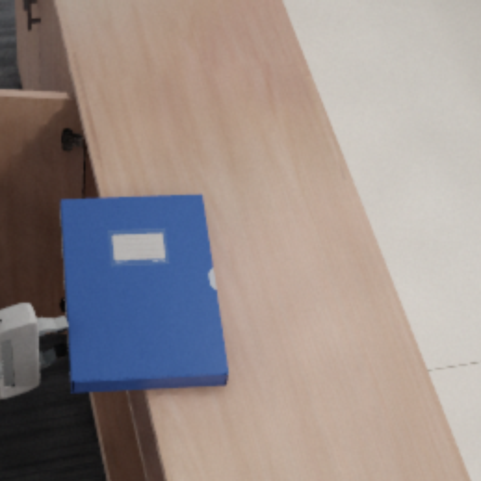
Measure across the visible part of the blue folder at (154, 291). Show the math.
True size ≈ 22.5 cm
Endpoints: (65, 296), (217, 288)
Size in the image = √((217 - 65)² + (296 - 288)²) = 152 px
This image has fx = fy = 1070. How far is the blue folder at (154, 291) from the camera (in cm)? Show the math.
Distance from the camera = focal length · true size / size in the image = 1070 · 22.5 / 152 = 158.4 cm
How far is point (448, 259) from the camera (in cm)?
185.4
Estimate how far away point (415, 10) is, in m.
2.19
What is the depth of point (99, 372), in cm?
149.8
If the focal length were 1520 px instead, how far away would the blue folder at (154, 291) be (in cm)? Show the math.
Distance from the camera = focal length · true size / size in the image = 1520 · 22.5 / 152 = 225.0 cm
